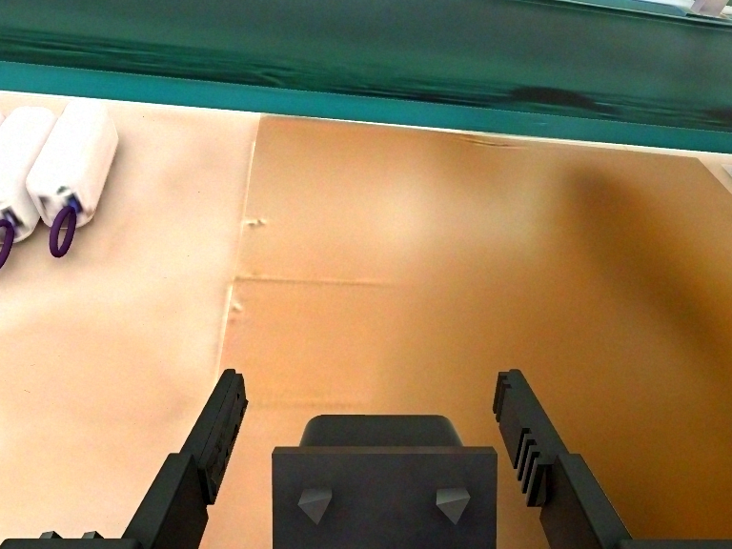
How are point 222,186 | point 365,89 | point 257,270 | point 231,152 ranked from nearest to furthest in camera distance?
point 257,270 < point 222,186 < point 231,152 < point 365,89

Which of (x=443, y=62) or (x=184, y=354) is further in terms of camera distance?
(x=443, y=62)

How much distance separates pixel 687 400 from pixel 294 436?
238 mm

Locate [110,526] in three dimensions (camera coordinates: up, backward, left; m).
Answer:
(-0.107, -0.188, 0.109)

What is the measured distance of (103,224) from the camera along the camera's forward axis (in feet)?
0.974

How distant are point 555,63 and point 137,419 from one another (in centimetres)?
68.9

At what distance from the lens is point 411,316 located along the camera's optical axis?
28.1cm

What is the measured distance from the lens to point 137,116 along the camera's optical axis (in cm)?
38.1

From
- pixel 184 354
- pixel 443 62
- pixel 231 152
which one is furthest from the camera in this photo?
pixel 443 62

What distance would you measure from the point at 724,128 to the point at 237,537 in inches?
28.66

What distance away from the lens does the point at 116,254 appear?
28.3 centimetres

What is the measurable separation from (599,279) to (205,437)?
306 millimetres

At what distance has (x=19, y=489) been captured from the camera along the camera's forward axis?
19.2cm

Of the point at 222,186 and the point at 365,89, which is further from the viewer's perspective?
the point at 365,89

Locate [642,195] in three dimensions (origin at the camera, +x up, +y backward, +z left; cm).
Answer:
(7.3, -41.5, -25.8)

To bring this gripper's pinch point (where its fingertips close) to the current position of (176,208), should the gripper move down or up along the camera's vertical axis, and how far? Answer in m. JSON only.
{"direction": "up", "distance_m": 0.086}

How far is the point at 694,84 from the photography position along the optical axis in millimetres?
674

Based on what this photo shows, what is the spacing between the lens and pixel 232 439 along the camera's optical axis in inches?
5.18

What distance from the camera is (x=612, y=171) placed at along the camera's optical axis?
436 millimetres

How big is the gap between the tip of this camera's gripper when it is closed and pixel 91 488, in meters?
0.145

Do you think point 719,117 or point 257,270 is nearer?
point 257,270

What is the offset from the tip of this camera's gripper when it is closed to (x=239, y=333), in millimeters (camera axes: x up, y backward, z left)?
(4, -108, 75)

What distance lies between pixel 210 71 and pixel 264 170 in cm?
20.3

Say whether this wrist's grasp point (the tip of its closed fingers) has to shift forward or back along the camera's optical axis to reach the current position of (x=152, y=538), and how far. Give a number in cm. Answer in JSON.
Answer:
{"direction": "back", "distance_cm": 5.8}

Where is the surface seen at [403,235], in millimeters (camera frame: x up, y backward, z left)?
(29, -329, -28)

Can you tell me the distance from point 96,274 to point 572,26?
838 millimetres

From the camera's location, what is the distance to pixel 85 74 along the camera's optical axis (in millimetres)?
420
